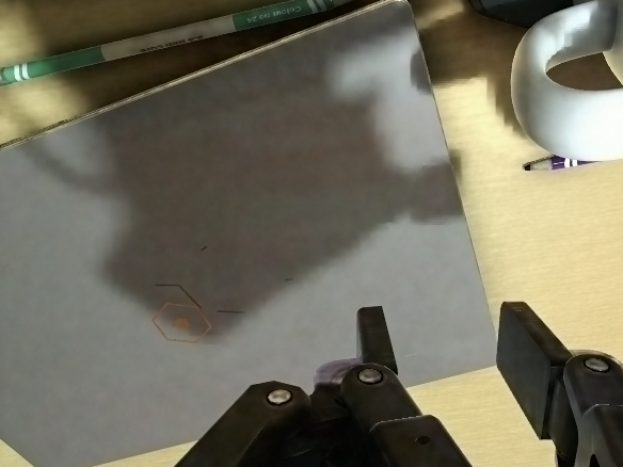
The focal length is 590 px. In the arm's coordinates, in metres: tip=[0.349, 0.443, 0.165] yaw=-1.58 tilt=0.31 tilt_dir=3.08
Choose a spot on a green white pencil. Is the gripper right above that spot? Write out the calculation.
Green white pencil: at (28, 69)
Where the gripper would land: (394, 130)
Offset right in the picture ≈ -0.163 m
Offset up in the picture ≈ 0.027 m
Picture right, in the arm's axes = (cos(yaw), sin(yaw)) = (cos(-1.58), sin(-1.58)) = (-0.009, -1.000)
Picture up, in the arm's axes = (-sin(yaw), cos(yaw)) = (1.000, -0.009)
Move = offset right × picture right + offset up × picture up = -0.163 × (-0.009, -1.000) + 0.027 × (1.000, -0.009) = (0.028, 0.163) m
Goal = tip + move = (0.349, 0.443) + (0.028, 0.163) = (0.377, 0.606) m
Length of the move = √(0.028² + 0.163²) = 0.165 m
Lined up (within 0.02 m)? 0.165 ≥ 0.02, so no
